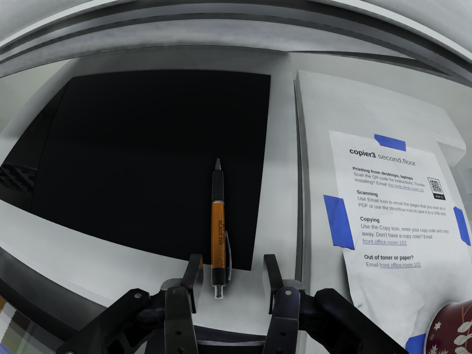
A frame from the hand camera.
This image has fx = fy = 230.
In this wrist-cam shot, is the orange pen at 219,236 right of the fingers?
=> no
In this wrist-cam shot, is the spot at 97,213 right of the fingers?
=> no
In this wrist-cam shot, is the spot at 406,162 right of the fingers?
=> yes
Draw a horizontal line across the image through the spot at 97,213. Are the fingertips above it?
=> no
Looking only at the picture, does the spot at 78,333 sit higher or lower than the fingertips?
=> lower
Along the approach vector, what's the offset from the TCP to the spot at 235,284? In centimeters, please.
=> 2
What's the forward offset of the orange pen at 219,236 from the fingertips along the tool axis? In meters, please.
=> 0.04
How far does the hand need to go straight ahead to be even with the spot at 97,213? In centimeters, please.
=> 6
